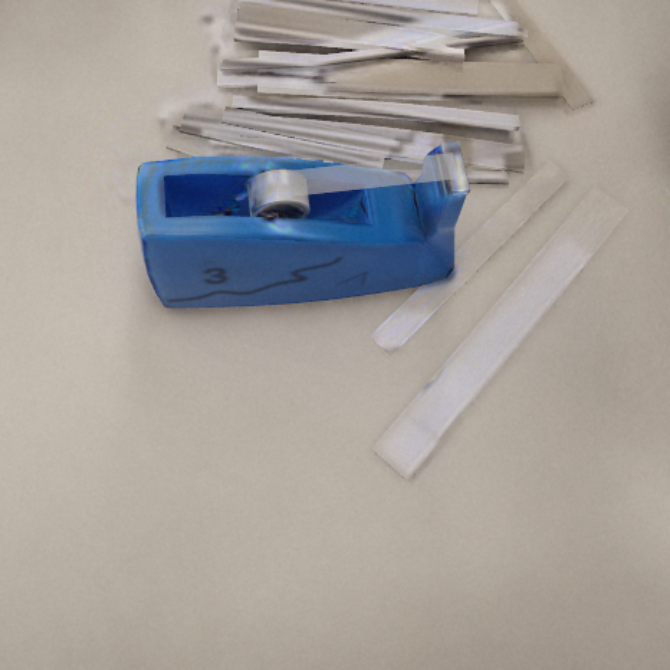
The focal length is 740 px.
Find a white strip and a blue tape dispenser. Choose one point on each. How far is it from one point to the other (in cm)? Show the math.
White strip: at (522, 311), depth ≈ 51.6 cm
Blue tape dispenser: at (255, 210), depth ≈ 46.3 cm
Difference in the image plane ≈ 20.0 cm
Depth difference = 51.6 - 46.3 = 5.3 cm
Total distance = √(difference in the image plane² + depth difference²) = √(20.0² + 5.3²) = 20.7 cm
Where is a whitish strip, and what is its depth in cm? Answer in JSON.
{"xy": [467, 256], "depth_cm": 53.3}
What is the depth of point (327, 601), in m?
0.45
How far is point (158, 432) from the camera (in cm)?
49.7
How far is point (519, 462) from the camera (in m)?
0.48
